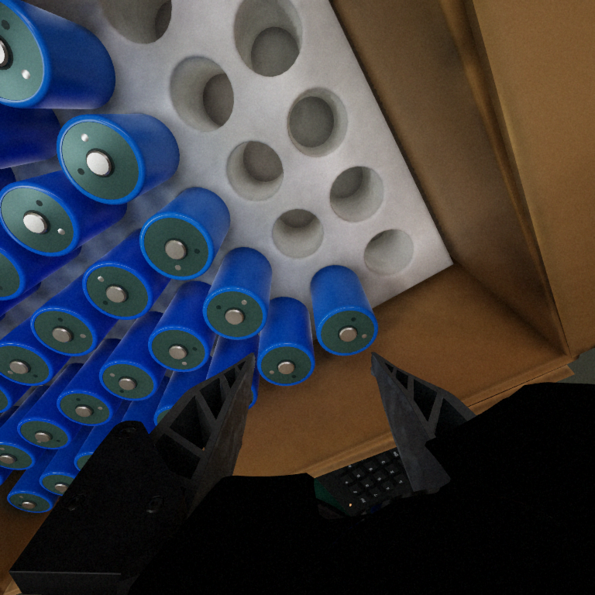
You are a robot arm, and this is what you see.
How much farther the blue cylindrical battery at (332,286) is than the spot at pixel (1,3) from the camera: 0.094 m.
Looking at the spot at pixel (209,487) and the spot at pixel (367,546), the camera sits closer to the spot at pixel (367,546).
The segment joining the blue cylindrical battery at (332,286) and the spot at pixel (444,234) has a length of 0.096 m.
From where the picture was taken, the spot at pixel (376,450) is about 0.177 m away.
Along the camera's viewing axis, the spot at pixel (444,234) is 0.232 m out.
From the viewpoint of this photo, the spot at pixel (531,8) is 0.079 m away.
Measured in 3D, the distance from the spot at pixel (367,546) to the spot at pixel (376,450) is 0.185 m.
